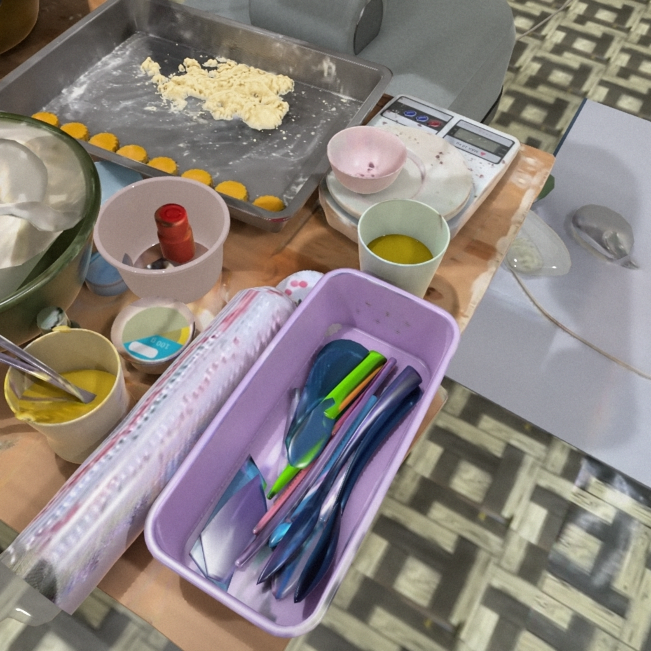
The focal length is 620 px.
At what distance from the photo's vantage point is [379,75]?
31.33 inches

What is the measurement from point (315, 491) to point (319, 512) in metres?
0.02

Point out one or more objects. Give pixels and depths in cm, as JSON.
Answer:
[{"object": "purple scraper", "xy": [233, 524], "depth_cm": 50.3}, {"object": "pink small bowl", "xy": [367, 158], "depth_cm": 69.4}, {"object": "navy utensil", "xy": [327, 547], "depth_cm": 48.1}]

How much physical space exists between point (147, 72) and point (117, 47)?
0.08 meters

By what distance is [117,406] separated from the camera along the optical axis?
1.632 ft

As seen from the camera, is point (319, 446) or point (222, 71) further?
point (222, 71)

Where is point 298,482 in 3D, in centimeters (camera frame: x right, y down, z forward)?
(-2.3, 13.3, 52.4)

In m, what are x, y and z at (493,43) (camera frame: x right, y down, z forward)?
(0.299, -0.504, 1.109)

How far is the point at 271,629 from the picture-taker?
39.7 cm

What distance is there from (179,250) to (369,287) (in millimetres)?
210

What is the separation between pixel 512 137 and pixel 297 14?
0.45 metres

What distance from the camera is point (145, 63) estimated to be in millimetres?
851

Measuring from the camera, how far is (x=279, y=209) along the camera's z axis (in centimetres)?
69.8

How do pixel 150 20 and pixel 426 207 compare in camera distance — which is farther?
pixel 150 20

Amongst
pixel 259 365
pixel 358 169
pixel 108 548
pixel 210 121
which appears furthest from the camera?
pixel 210 121

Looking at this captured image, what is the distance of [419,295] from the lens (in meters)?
0.61

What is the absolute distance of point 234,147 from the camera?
0.77 m

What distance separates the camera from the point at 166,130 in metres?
0.78
